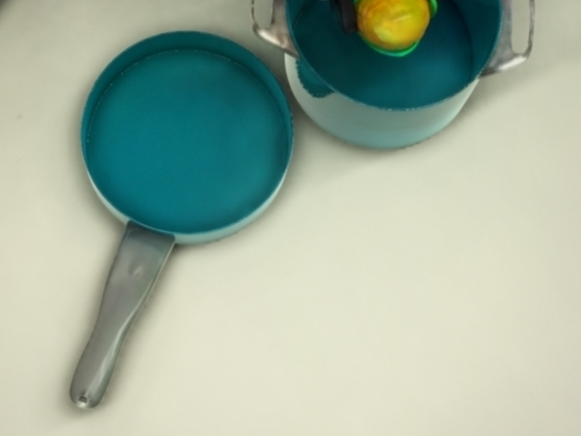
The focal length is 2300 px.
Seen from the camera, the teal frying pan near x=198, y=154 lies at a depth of 125 cm.
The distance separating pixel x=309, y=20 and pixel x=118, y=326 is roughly 21 cm.
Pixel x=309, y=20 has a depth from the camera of 127 cm.
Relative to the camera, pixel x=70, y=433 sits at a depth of 121 cm.
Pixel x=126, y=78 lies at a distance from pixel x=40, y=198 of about 8 cm.
